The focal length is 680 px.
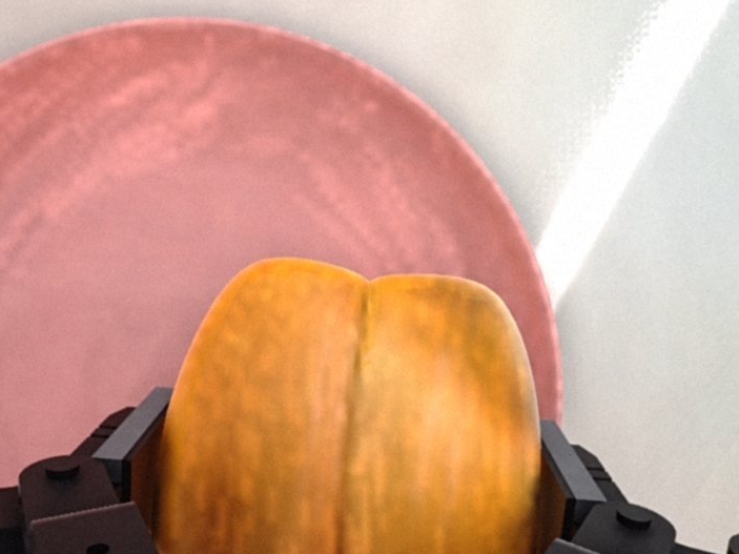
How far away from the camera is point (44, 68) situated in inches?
7.14

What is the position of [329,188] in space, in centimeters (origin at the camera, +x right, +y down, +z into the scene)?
(-1.2, -2.6, 20.2)

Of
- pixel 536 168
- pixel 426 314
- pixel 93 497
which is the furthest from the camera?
pixel 536 168

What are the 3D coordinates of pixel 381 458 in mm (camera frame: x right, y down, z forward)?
(2, 29, 109)

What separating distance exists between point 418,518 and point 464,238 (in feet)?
0.330

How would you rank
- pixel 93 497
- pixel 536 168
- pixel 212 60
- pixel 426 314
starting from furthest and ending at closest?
pixel 536 168 > pixel 212 60 > pixel 426 314 > pixel 93 497

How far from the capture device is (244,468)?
109 mm

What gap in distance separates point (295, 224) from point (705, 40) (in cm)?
13.8

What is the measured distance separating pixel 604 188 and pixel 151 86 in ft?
0.452

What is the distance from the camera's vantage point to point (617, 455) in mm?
208

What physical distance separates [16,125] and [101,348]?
0.068 m

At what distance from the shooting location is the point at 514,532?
0.116 meters

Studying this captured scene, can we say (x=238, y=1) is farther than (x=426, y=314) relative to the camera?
Yes

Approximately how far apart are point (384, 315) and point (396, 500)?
0.030 metres

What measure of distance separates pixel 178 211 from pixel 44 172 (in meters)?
0.040

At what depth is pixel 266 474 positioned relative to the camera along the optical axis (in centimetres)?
10.8

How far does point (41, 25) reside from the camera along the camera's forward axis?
20.7 centimetres

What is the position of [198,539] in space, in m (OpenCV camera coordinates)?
(-0.028, 0.043, 0.112)

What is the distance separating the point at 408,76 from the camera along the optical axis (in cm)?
20.9

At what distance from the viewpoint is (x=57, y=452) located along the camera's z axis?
201 mm

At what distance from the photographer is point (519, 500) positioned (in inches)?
4.61

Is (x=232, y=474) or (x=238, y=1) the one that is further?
(x=238, y=1)

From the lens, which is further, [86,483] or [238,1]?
[238,1]
